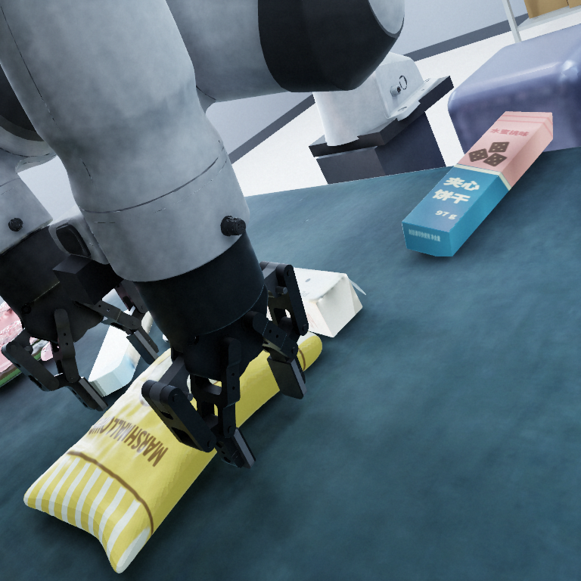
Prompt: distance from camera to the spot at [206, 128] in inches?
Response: 13.7 in.

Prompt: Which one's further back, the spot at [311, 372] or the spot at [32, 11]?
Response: The spot at [311, 372].

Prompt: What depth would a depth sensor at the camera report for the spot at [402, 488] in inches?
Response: 15.3 in.

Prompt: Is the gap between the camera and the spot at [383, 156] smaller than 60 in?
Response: Yes.

